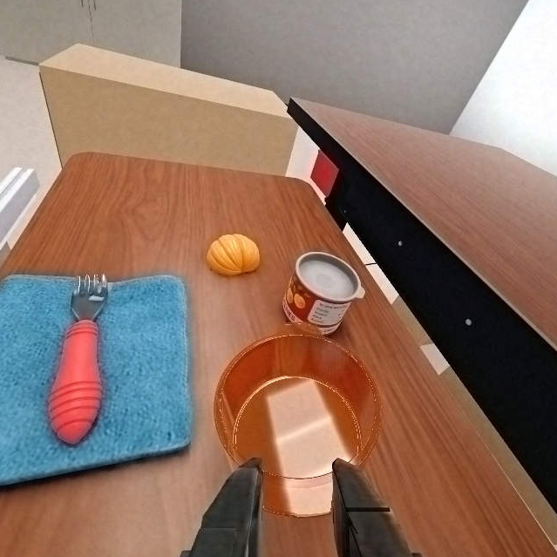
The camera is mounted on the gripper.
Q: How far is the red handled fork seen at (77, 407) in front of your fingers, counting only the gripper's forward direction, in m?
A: 0.05 m along the approach axis.
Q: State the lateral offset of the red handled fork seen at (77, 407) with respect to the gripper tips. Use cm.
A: 12 cm to the left or so.
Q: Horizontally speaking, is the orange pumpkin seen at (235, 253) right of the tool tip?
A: No
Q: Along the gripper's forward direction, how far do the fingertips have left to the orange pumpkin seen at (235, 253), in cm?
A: 18 cm ahead.
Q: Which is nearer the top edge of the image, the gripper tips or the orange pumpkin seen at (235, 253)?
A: The orange pumpkin seen at (235, 253) is nearer the top of the image than the gripper tips.
